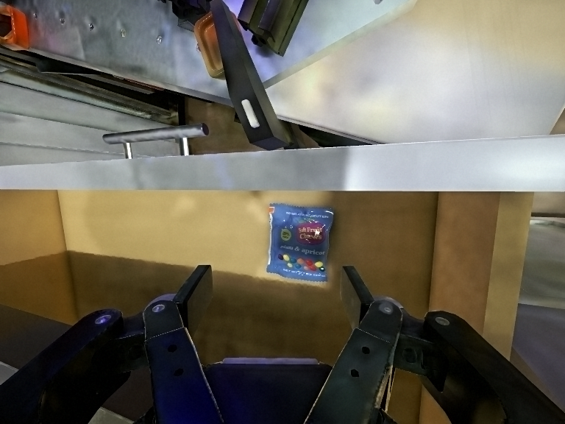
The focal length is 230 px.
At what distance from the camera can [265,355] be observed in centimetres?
28.9

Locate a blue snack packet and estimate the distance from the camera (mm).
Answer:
[298, 248], 240 mm

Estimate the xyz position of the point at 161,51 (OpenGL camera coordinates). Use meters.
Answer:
(-0.096, 0.127, -0.186)

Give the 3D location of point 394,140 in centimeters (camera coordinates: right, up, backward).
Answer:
(7.2, 4.6, -15.0)

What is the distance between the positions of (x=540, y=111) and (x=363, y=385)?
16.7 centimetres

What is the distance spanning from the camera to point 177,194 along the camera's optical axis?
298 millimetres

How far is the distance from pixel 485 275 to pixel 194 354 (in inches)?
5.51

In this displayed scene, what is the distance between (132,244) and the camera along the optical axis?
33.8 cm

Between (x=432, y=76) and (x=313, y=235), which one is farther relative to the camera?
(x=313, y=235)

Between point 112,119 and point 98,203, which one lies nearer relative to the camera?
point 98,203

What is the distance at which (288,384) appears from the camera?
6.4 centimetres

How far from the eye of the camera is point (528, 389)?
6.0 cm

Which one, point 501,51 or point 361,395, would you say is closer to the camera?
point 361,395

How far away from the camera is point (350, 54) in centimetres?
15.1

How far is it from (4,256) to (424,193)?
0.530 metres

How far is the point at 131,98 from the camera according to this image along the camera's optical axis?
84.0 centimetres

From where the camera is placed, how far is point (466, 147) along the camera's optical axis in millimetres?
86
